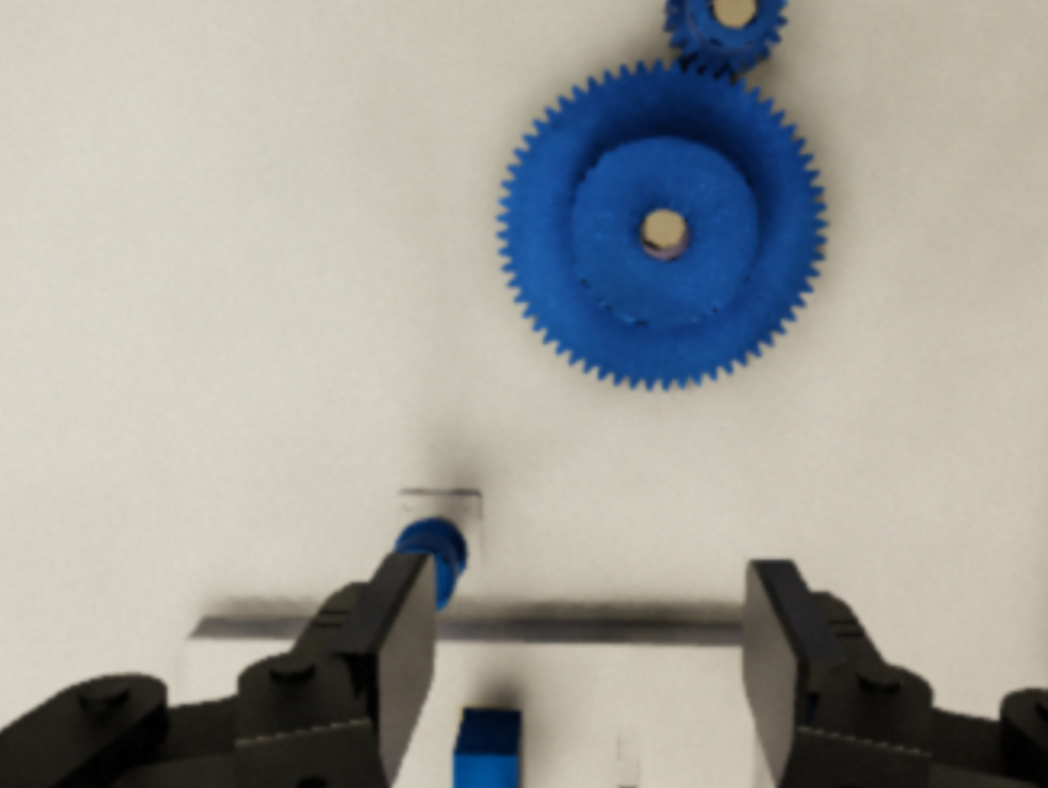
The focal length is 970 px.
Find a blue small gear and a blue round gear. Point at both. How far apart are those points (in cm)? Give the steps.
Blue small gear: pixel (692, 36), depth ≈ 17.6 cm
Blue round gear: pixel (750, 172), depth ≈ 18.0 cm
Offset across the image ≈ 2.6 cm
Depth offset = 18.0 − 17.6 = 0.4 cm
Total distance = √(offset across the image² + depth offset²) = √(2.6² + 0.4²) = 2.6 cm
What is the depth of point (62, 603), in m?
0.203
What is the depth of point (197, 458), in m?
0.198
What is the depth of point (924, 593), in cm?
20.4
